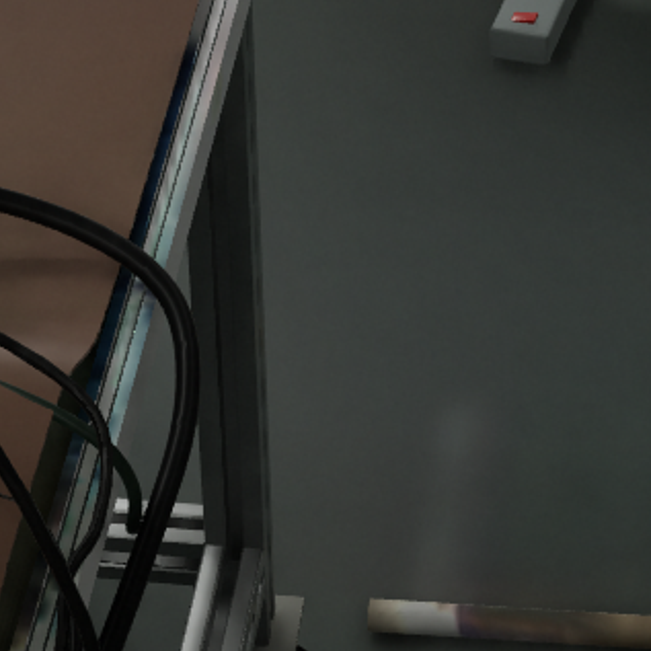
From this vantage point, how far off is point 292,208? 2.61 m.
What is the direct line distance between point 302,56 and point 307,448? 0.54 m.
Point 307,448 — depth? 2.37 m.
